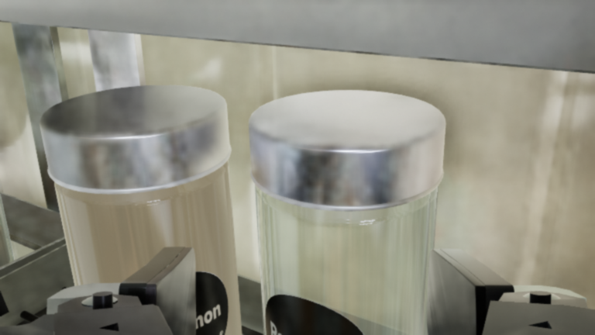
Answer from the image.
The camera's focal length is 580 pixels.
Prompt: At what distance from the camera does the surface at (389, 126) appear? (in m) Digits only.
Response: 0.122

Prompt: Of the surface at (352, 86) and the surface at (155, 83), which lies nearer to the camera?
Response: surface at (352, 86)

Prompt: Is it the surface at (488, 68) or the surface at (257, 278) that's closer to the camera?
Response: surface at (488, 68)

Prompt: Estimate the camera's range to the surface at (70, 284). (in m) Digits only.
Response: 0.240

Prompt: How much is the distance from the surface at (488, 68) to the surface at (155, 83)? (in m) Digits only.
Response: 0.117

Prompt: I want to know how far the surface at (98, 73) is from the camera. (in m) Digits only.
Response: 0.218

